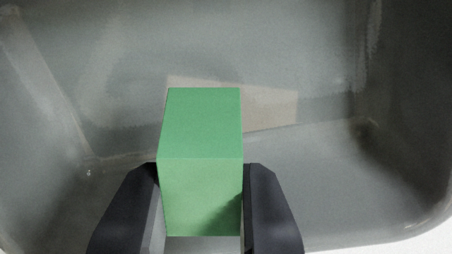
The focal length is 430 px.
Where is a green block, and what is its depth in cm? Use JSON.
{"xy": [209, 160], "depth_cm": 12.6}
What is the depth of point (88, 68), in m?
0.23
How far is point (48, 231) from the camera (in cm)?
24.8
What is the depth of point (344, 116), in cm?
25.7
